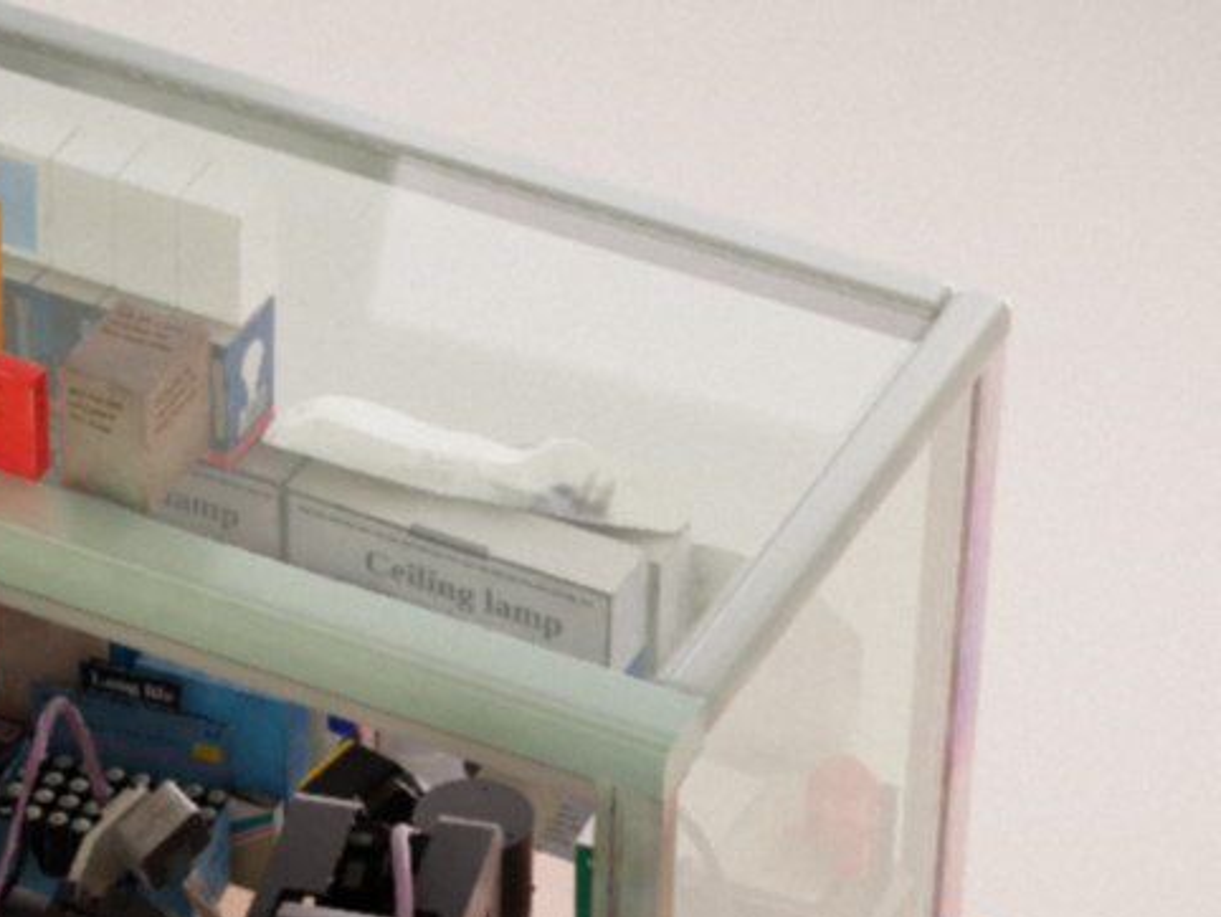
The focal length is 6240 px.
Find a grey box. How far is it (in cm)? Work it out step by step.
Position in the image: (120, 373)
Edge pixels: (134, 304), (134, 509)
Size in the image = 509 - 304 = 205 px
Physical size ≈ 9.6 cm
Depth = focal length · physical size / size in the image = 6240 · 9.6 / 205 = 292.2 cm
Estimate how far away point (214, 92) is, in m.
3.171
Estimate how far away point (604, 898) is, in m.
2.840
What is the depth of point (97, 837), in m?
3.073
